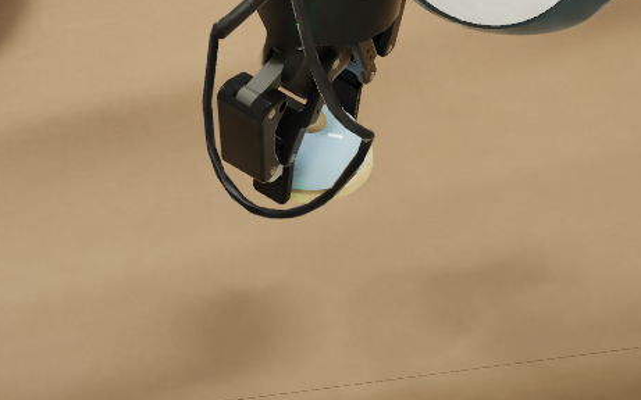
**Question:** I'd like the distance from the camera to the point at x=526, y=289. Answer in a sentence.
**Answer:** Measured from the camera, the point at x=526, y=289 is 30.1 inches away.

**Question:** Let me know the depth of the point at x=593, y=354. Answer in a sentence.
**Answer:** The depth of the point at x=593, y=354 is 28.6 inches.

**Question:** Estimate, in the real 3D scene, the distance from the point at x=526, y=289 to the point at x=620, y=117. Answer in a sentence.
**Answer:** The segment joining the point at x=526, y=289 and the point at x=620, y=117 has a length of 6.9 inches.

**Question:** distance camera the point at x=512, y=182
Answer in a sentence.
**Answer:** The point at x=512, y=182 appears at a camera distance of 32.8 inches.

